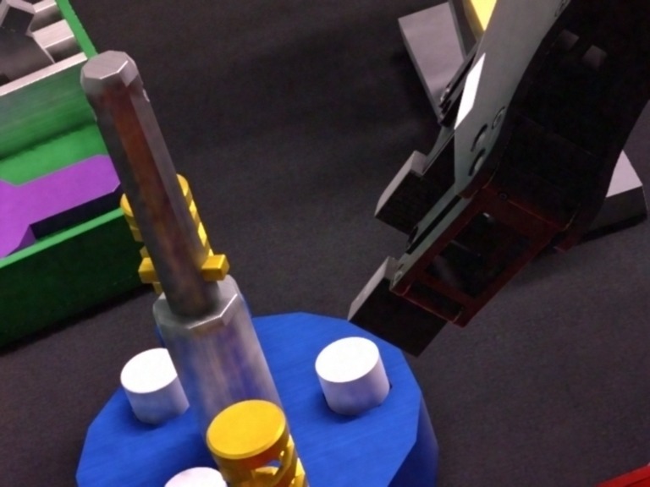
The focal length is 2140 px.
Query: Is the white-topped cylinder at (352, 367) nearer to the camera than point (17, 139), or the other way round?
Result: Measured from the camera, the closer of point (17, 139) and the white-topped cylinder at (352, 367) is the white-topped cylinder at (352, 367).
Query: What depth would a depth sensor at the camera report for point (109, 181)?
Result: From where the picture was taken, point (109, 181) is about 70.9 centimeters away.
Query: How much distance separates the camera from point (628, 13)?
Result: The camera depth at point (628, 13) is 41.3 centimeters.
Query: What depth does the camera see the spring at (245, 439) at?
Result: The camera depth at the spring at (245, 439) is 52.0 centimeters.
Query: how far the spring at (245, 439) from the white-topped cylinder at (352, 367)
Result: Between the spring at (245, 439) and the white-topped cylinder at (352, 367), the distance is 7.5 centimeters.
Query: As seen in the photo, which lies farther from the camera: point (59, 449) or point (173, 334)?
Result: As for point (59, 449) and point (173, 334), the farther away is point (59, 449).
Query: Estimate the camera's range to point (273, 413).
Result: In camera coordinates, point (273, 413) has a depth of 52.4 centimeters.
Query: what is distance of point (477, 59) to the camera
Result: Relative to the camera, point (477, 59) sits at a depth of 46.7 centimeters.
